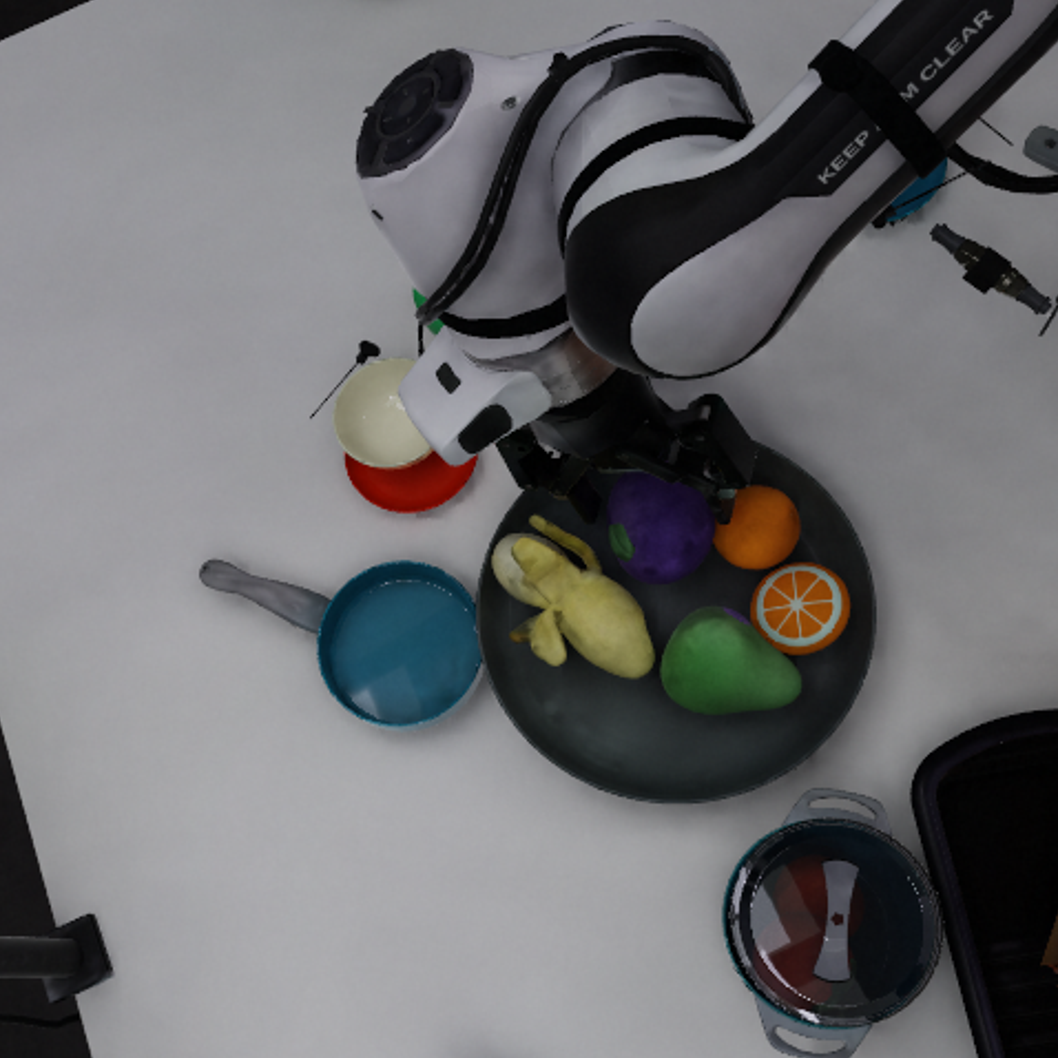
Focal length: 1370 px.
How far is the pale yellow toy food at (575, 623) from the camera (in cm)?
87.1
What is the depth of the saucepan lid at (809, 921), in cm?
72.4
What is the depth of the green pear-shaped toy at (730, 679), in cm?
83.3
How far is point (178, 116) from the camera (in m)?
1.08
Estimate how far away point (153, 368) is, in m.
1.02
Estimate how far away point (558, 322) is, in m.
0.68
